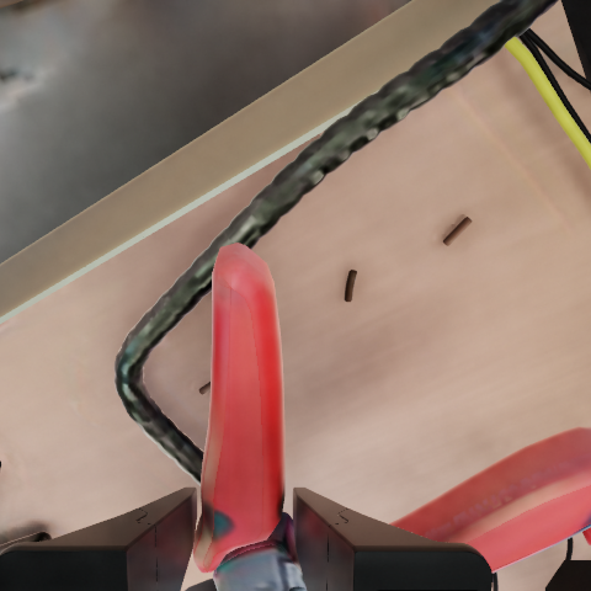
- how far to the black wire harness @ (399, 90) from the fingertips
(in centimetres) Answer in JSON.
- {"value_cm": 14.0}
